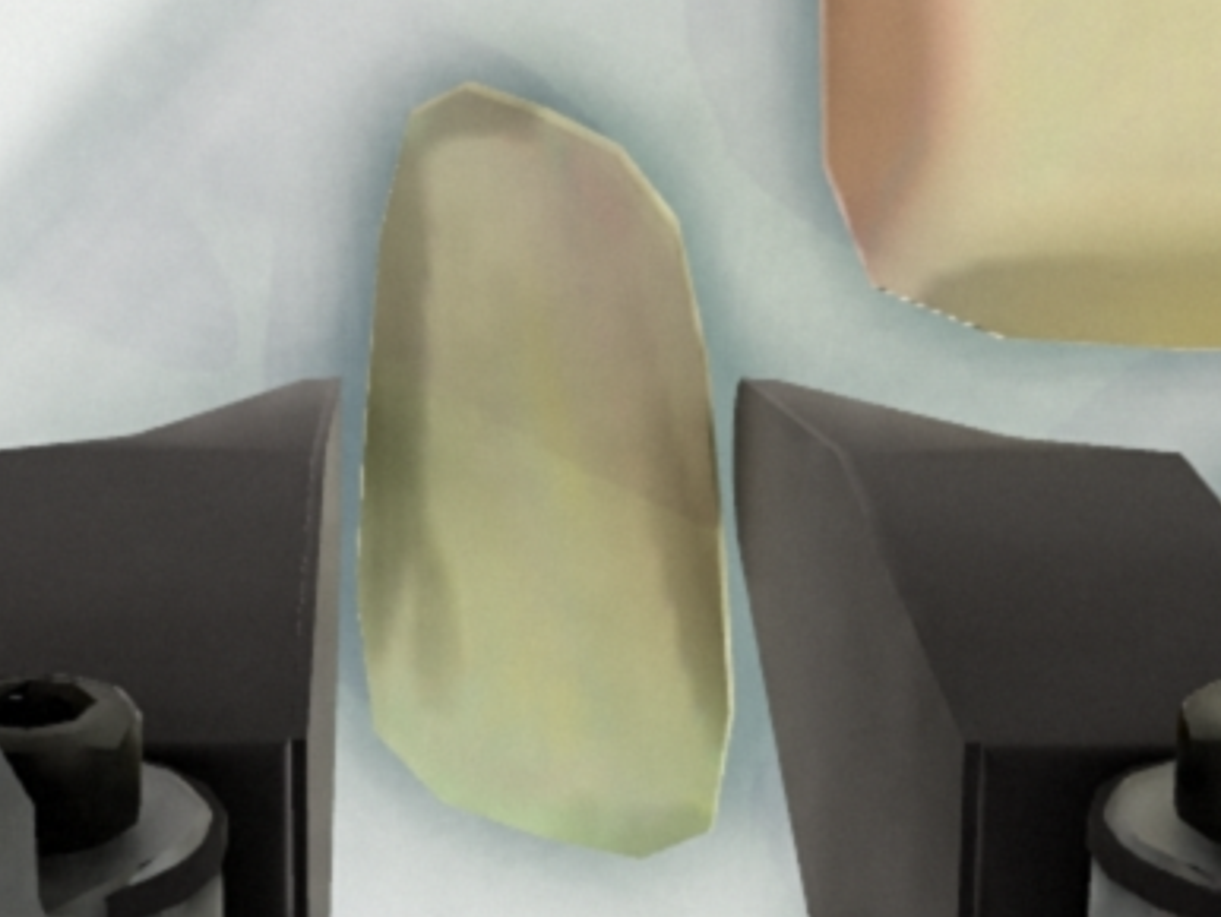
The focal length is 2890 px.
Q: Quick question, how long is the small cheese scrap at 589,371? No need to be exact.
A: roughly 3 cm
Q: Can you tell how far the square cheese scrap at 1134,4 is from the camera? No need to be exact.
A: roughly 13 cm
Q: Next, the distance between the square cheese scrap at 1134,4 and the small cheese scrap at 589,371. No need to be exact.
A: roughly 3 cm
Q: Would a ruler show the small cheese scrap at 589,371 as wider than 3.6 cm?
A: no
